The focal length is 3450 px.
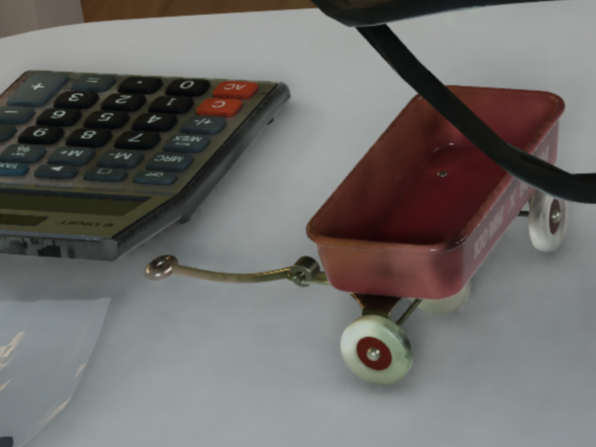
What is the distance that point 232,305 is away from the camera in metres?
1.05

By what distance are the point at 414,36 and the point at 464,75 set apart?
4.0cm

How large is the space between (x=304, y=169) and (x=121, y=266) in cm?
7.8

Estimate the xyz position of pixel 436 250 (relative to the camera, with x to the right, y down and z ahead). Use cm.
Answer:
(3.9, 0.8, 97.8)

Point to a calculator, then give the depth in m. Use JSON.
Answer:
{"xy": [154, 165], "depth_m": 1.114}

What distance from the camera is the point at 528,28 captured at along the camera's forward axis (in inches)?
47.28

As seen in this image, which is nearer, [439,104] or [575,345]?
[439,104]

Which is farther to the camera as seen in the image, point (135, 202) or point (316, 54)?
point (316, 54)

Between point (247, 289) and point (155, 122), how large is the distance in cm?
10.3

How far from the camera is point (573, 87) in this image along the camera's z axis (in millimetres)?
1155

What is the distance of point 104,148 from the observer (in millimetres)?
1135

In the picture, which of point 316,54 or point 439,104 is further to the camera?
point 316,54

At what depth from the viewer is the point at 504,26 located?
3.954 feet

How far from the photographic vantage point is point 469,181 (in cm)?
105.3

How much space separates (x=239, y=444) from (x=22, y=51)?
11.91 inches

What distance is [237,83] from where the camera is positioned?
116.5 cm

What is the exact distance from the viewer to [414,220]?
3.395 feet

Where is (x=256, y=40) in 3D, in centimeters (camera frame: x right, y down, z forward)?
(-1.5, -6.5, 122.5)
